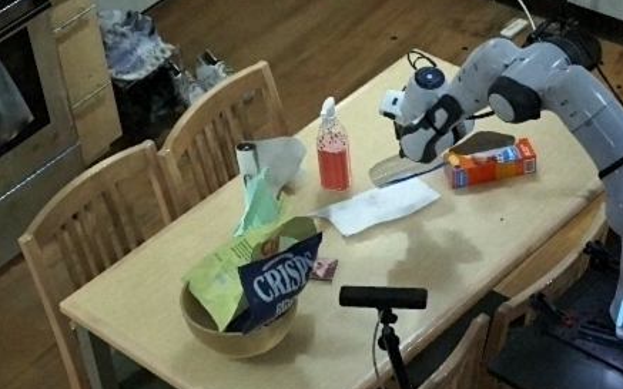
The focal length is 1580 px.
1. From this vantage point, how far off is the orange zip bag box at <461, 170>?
The estimated depth of the orange zip bag box at <461, 170> from the camera is 3.89 m.
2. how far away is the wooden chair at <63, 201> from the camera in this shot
The photo places the wooden chair at <63, 201> at a depth of 3.86 m.
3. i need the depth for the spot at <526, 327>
The camera's distance to the spot at <526, 327> comes out to 3.40 m.
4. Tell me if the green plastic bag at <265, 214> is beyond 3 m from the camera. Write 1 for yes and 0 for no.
1
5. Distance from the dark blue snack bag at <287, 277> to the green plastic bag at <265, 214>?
Taking depth into account, the green plastic bag at <265, 214> and the dark blue snack bag at <287, 277> are 0.28 m apart.
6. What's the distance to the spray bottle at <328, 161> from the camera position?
Seen from the camera, the spray bottle at <328, 161> lies at a depth of 3.90 m.
